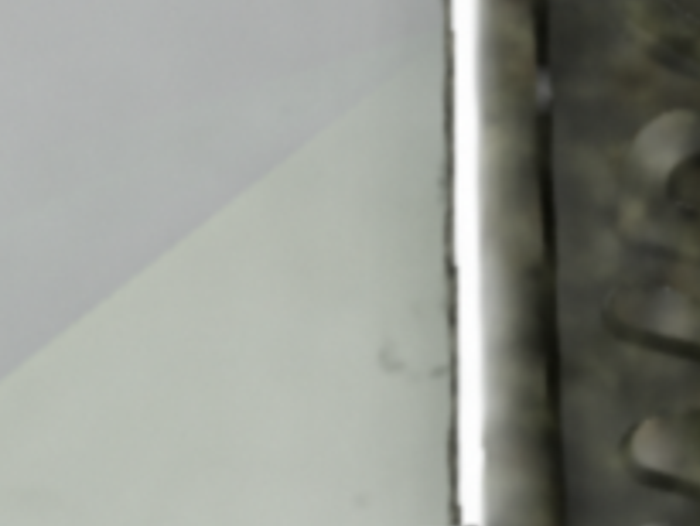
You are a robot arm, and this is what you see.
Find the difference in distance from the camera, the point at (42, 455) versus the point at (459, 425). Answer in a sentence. In this image, the point at (42, 455) is behind the point at (459, 425) by roughly 3.4 centimetres.
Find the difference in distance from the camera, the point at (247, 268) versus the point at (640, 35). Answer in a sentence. In this image, the point at (247, 268) is behind the point at (640, 35) by roughly 5.2 centimetres.
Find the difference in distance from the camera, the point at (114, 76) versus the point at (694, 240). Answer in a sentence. In this image, the point at (114, 76) is behind the point at (694, 240) by roughly 7.5 centimetres.
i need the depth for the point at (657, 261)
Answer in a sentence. The camera sees the point at (657, 261) at a depth of 17.0 centimetres.
